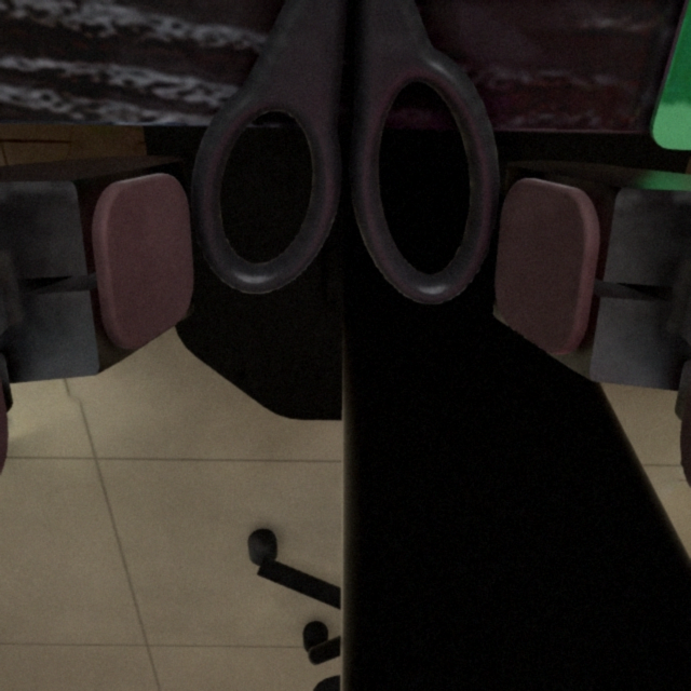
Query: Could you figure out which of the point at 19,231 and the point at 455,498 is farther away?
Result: The point at 455,498.
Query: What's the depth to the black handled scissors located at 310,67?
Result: 0.119 meters.
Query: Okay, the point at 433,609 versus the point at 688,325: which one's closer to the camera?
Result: The point at 688,325.
